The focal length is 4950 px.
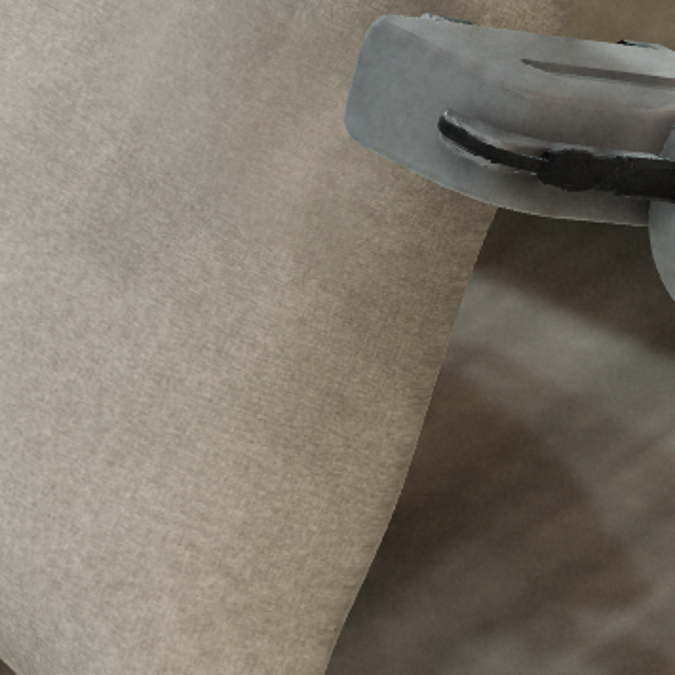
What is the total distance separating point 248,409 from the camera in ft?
4.826

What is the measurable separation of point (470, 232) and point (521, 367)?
0.859 ft

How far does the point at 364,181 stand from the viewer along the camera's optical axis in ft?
4.784

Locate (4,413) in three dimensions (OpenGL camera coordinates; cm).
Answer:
(-10.0, -2.3, -149.5)

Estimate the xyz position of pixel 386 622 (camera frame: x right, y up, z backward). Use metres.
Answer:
(0.016, -0.093, -1.605)

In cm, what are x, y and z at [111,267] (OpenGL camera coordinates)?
(-6.8, 2.1, -148.0)

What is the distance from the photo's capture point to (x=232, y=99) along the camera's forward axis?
1463 mm

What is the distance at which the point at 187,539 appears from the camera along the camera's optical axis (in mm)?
1477

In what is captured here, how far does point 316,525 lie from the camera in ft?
4.863

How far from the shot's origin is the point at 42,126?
58.81 inches

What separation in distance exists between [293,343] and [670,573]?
0.205 m

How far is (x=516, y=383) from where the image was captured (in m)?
1.719

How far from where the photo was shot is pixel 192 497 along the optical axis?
1477mm

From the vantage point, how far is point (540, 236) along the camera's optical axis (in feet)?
5.909
